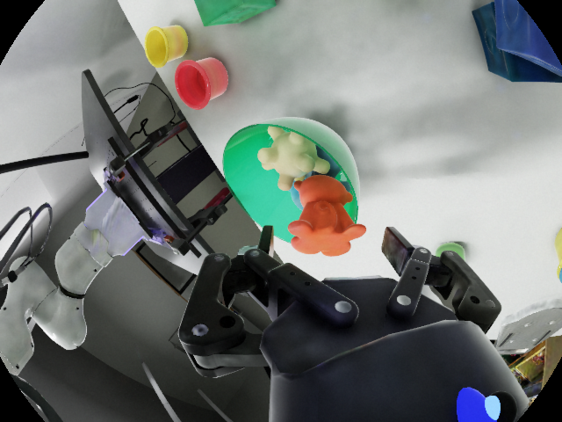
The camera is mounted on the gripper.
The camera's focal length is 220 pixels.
You point straight at the red cup at (209, 76) after moving 124 mm to the left and 148 mm up.
The range from the camera to the yellow cup at (157, 52) is 227 mm.
With respect to the gripper tips, the lateral displacement of the yellow cup at (157, 52) is 224 mm to the left.
